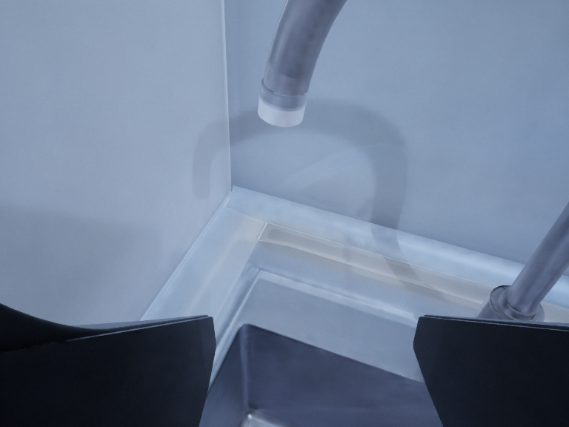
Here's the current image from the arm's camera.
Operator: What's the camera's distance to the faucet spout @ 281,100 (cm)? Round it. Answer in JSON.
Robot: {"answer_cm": 19}
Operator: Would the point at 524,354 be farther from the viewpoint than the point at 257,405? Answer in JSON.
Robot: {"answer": false}
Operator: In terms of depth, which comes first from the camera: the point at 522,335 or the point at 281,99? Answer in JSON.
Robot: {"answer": "point at 522,335"}
